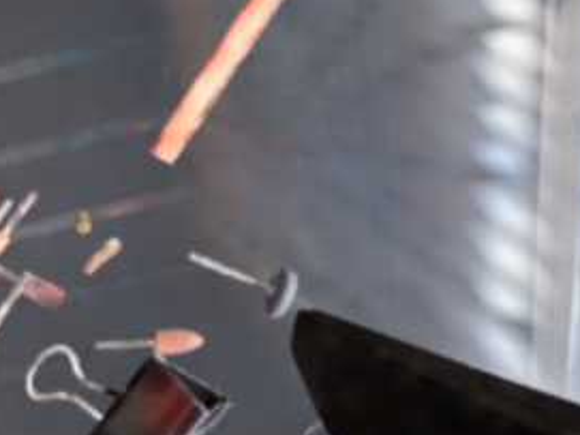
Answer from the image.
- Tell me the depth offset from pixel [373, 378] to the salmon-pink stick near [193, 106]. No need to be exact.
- 8cm
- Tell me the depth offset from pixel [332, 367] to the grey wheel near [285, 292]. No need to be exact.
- 9cm
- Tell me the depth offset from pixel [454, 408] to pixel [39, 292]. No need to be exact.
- 8cm
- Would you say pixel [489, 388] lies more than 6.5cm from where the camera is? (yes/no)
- yes
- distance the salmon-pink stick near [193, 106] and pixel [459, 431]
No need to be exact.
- 13cm
